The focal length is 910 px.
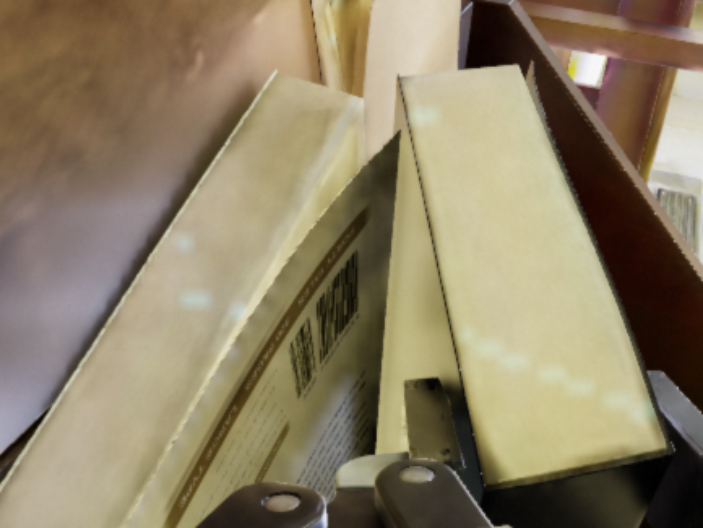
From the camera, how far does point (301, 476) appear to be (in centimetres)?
23.4

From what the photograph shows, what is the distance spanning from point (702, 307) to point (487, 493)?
1.222ft

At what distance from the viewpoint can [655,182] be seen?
141.0 centimetres

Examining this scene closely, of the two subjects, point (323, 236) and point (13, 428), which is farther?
point (323, 236)

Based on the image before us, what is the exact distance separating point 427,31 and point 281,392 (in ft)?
0.53

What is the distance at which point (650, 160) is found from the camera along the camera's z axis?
93.6 cm

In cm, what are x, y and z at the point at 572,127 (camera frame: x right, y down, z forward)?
(10.9, -6.7, 44.6)

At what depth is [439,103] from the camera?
0.20m

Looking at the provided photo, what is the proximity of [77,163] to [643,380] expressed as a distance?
10.3cm

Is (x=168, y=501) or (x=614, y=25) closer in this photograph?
(x=168, y=501)

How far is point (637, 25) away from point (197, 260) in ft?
2.51

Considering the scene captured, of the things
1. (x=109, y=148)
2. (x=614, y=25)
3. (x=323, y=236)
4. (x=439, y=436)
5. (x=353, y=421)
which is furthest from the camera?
(x=614, y=25)

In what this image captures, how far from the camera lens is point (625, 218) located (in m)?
0.46

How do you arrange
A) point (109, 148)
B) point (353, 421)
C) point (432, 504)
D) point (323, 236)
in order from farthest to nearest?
point (353, 421), point (323, 236), point (109, 148), point (432, 504)

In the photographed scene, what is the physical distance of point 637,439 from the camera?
13.7 cm

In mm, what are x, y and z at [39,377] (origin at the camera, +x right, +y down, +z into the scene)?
(-53, 19, 156)

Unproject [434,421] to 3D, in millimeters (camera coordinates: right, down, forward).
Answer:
(14, 26, 147)

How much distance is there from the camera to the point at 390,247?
230mm

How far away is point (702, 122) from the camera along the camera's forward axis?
1.80 metres

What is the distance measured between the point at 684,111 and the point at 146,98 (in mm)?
1838

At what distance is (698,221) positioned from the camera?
1.30m

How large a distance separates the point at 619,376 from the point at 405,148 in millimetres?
75

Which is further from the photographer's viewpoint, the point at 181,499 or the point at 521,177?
the point at 521,177
